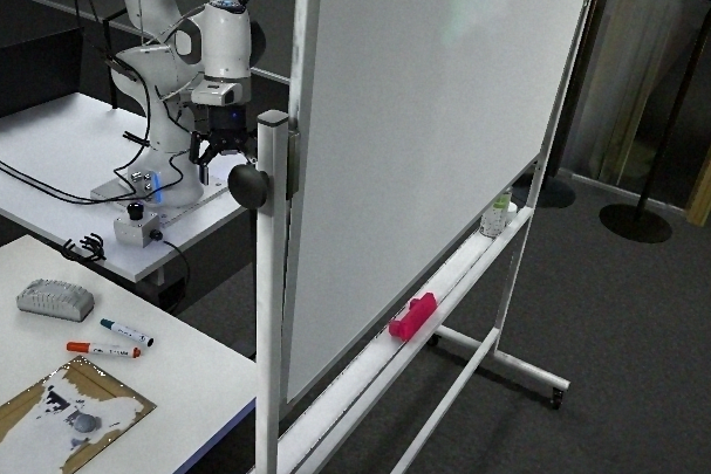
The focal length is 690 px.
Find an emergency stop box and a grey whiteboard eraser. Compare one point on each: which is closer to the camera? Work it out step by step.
Emergency stop box: pixel (131, 225), depth ≈ 155.7 cm
Grey whiteboard eraser: pixel (77, 303), depth ≈ 137.3 cm
Compare the depths: 137.3 < 155.7
Answer: grey whiteboard eraser
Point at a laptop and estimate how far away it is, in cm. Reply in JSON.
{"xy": [6, 81], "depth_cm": 200.6}
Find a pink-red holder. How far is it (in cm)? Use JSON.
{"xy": [410, 322], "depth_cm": 150.0}
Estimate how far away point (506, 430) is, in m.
2.190
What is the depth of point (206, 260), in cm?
280.8
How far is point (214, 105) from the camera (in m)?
1.291
